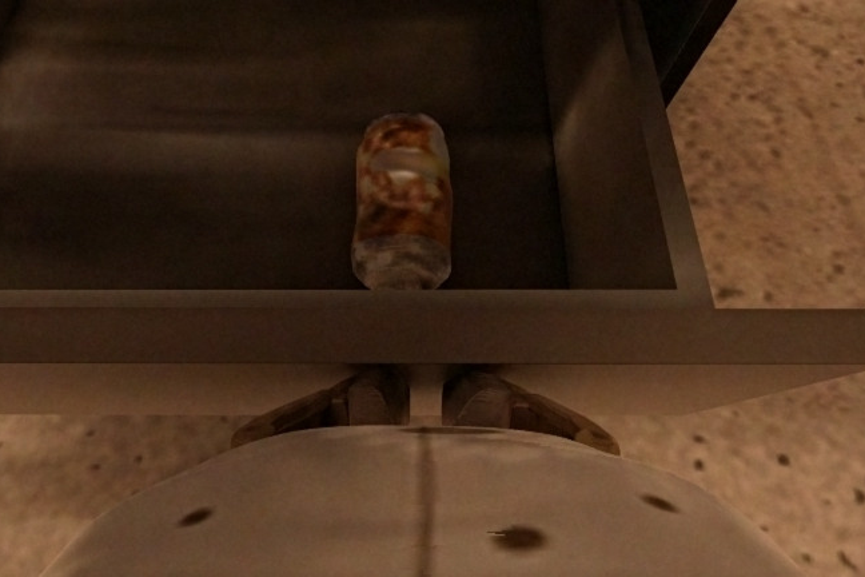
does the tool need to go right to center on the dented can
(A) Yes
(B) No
(B)

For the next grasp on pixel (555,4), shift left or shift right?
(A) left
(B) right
(B)

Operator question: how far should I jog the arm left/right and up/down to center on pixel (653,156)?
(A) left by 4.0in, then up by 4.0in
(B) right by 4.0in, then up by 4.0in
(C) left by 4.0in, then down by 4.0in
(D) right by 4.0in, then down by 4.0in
(B)

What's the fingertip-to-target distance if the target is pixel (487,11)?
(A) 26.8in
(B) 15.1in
(B)

